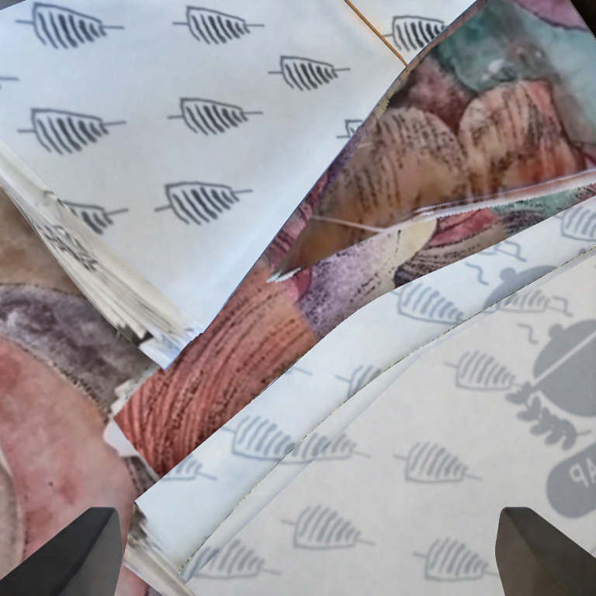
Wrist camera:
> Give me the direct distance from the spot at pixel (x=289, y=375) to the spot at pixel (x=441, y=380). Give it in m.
0.055 m
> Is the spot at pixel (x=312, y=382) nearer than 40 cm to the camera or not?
yes
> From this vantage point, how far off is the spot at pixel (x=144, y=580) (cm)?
20.0 cm
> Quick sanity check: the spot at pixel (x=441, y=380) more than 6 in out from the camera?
yes
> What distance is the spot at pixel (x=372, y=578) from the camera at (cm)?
19.7 cm
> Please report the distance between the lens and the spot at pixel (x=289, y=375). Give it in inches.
8.1 in
